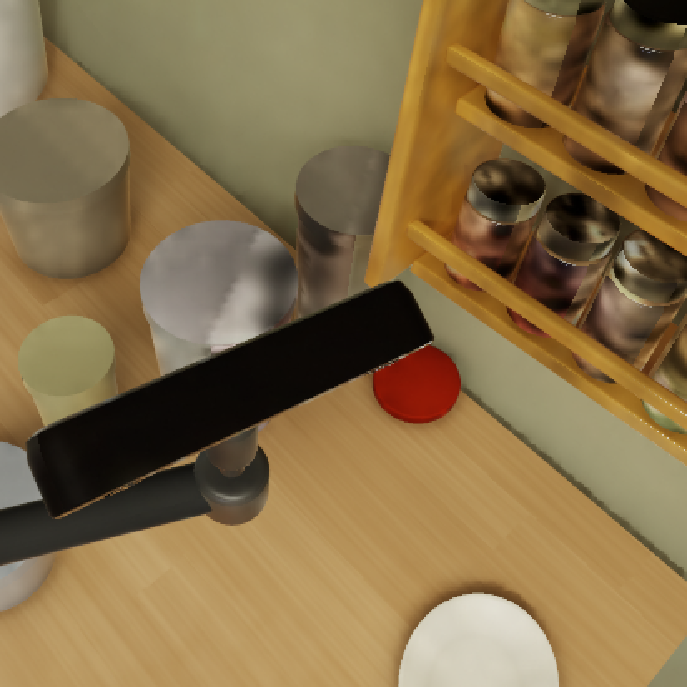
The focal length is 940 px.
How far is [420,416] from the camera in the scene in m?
0.76

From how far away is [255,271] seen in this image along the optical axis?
64.6 centimetres

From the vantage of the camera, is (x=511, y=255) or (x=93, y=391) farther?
(x=93, y=391)

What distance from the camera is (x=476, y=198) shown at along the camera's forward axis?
53.2 centimetres

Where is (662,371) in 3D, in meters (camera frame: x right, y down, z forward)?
(0.170, 0.014, 0.521)

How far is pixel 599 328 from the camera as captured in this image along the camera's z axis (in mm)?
526

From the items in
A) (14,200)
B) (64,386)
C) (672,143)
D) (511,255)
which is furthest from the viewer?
(14,200)

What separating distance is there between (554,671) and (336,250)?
1.018 ft

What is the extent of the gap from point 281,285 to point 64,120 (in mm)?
277

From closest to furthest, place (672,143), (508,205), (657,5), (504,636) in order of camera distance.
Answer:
(657,5), (672,143), (508,205), (504,636)

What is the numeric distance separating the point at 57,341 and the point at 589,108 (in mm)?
375

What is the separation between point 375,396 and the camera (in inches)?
30.46

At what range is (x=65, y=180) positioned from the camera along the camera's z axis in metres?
0.73

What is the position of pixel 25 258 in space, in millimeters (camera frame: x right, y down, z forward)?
(-280, -75, 804)

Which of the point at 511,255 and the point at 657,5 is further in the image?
the point at 511,255

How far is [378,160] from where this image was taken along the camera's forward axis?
65.9cm

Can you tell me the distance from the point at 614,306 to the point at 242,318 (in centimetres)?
24.0

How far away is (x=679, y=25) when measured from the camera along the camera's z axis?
39.4 cm

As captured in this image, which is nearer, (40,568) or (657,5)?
(657,5)

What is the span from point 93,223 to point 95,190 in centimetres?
4.2

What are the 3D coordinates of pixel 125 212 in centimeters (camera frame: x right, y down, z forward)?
(-19.0, -11.5, 80.0)

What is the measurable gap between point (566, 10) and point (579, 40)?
20 millimetres

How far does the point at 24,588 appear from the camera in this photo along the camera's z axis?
63.8 cm
